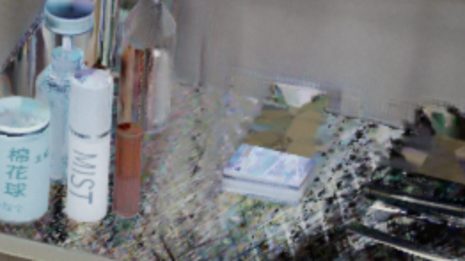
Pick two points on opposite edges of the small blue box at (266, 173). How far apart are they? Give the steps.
True size: about 7.0 cm
Endpoints: (226, 165), (312, 184)
Size in the image = sqrt((312 - 226)^2 + (184 - 165)^2) = 88 px
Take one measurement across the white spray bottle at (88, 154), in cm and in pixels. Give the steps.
True size: about 12.2 cm
Endpoints: (85, 221), (92, 69)
Size in the image = sqrt((92 - 85)^2 + (221 - 69)^2) = 152 px
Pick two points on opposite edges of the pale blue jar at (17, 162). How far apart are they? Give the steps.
True size: about 9.9 cm
Endpoints: (17, 95), (17, 225)
Size in the image = 225 - 95 = 130 px
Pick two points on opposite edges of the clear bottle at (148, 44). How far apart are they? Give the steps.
True size: about 4.2 cm
Endpoints: (122, 42), (173, 46)
Size in the image = sqrt((173 - 122)^2 + (46 - 42)^2) = 51 px
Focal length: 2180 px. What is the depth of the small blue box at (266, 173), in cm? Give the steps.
Distance = focal length * true size / size in the image = 2180 * 7.0 / 88 = 173.4 cm
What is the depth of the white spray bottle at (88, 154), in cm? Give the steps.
Distance = focal length * true size / size in the image = 2180 * 12.2 / 152 = 175.0 cm
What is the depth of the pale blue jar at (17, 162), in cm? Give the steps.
Distance = focal length * true size / size in the image = 2180 * 9.9 / 130 = 166.0 cm
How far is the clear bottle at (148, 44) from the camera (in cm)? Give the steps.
Distance = focal length * true size / size in the image = 2180 * 4.2 / 51 = 179.5 cm
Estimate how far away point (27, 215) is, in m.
1.673
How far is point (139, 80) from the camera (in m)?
1.777
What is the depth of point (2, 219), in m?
1.676
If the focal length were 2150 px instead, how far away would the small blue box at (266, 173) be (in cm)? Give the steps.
Distance = focal length * true size / size in the image = 2150 * 7.0 / 88 = 171.0 cm
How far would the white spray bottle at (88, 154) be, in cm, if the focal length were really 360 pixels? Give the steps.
Distance = focal length * true size / size in the image = 360 * 12.2 / 152 = 28.9 cm
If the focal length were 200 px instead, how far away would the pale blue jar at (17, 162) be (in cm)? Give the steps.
Distance = focal length * true size / size in the image = 200 * 9.9 / 130 = 15.2 cm
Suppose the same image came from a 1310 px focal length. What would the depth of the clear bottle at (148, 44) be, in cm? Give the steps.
Distance = focal length * true size / size in the image = 1310 * 4.2 / 51 = 107.9 cm
